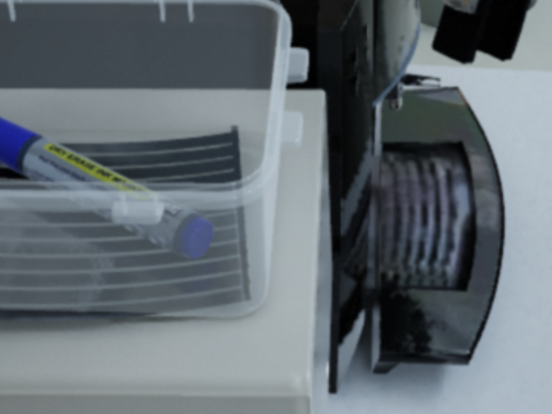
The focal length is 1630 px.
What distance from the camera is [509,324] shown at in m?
1.144

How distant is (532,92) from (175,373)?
2.502ft

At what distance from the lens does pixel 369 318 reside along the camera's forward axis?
115.4 centimetres

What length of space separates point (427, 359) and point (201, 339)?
0.461 metres

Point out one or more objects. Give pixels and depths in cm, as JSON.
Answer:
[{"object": "clear plastic container", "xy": [103, 49], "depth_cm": 68.9}, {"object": "slatted grate", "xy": [147, 174], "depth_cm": 69.6}]

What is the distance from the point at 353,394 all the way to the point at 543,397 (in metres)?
0.128

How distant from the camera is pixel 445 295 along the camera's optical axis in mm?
1109

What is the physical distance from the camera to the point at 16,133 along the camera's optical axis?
69.0 cm

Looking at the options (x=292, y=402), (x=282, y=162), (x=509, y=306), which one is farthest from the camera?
(x=509, y=306)

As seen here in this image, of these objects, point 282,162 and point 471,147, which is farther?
point 471,147

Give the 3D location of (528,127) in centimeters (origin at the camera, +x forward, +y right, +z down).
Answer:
(129.4, 20.2, -6.4)

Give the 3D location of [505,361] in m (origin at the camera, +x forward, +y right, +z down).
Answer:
(1.120, 0.158, 0.107)

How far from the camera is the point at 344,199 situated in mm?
980

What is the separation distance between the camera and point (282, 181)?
2.278 ft

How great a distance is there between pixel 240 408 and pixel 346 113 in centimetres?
33.9

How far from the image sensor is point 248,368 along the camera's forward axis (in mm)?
621

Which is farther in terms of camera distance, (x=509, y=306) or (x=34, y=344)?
(x=509, y=306)

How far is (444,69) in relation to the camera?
1.351m
